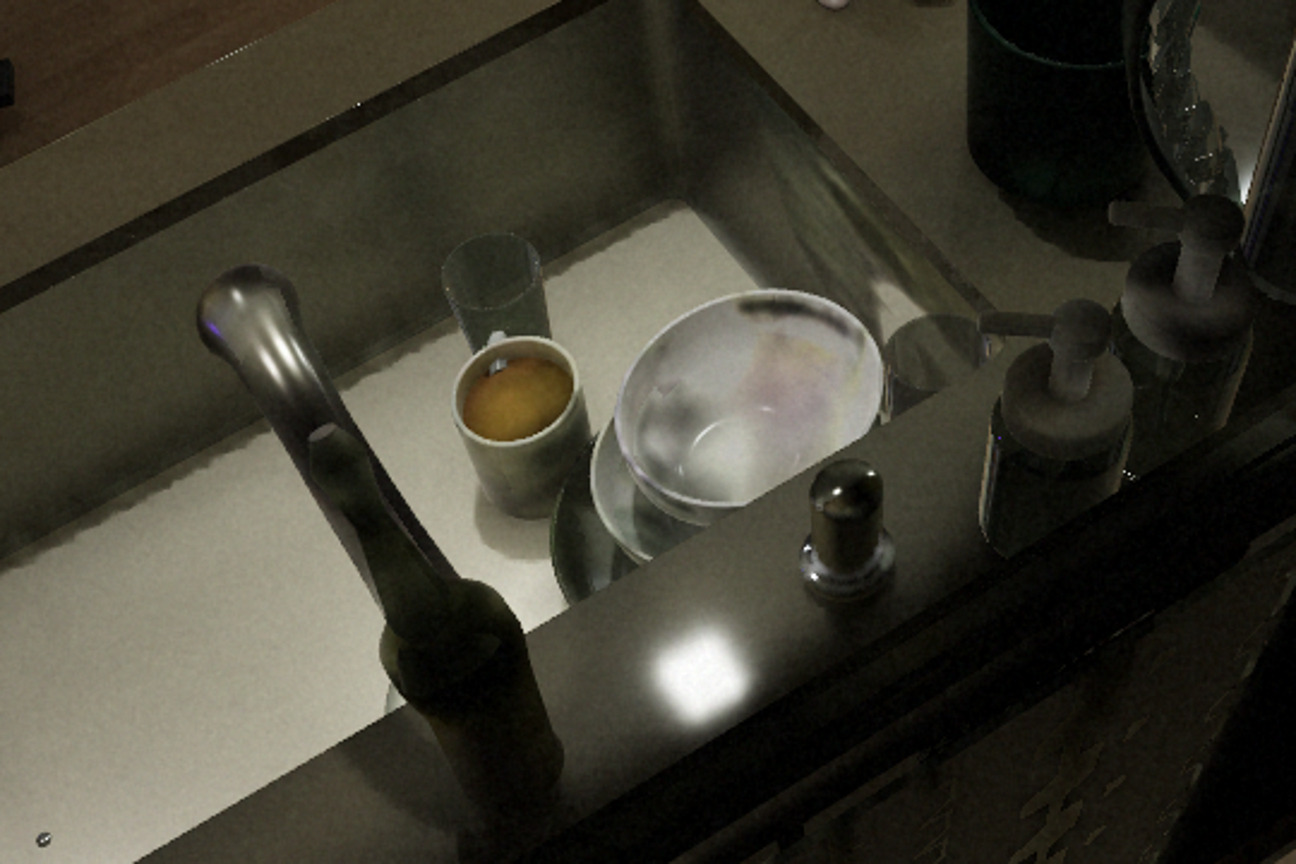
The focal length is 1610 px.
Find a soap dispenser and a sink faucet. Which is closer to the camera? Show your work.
Soap dispenser: at (1045, 433), depth ≈ 68.6 cm
Sink faucet: at (351, 469), depth ≈ 60.0 cm
Comparison: 60.0 < 68.6
Closer: sink faucet
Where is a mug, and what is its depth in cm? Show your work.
Pixel: (514, 402)
Endpoints: (501, 331), (543, 517)
Size in the image = sqrt((543 - 501)^2 + (517 - 331)^2) = 191 px
Actual size ≈ 12.8 cm
Depth = focal length * actual size / size in the image = 1610 * 12.8 / 191 = 107.9 cm
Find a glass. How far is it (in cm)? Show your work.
Pixel: (478, 296)
Endpoints: (448, 299), (542, 282)
Size in the image = sqrt((542 - 448)^2 + (299 - 282)^2) = 96 px
Actual size ≈ 6.4 cm
Depth = focal length * actual size / size in the image = 1610 * 6.4 / 96 = 107.3 cm
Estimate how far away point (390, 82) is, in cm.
102.4
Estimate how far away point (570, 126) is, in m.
1.14
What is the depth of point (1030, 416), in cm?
69.0
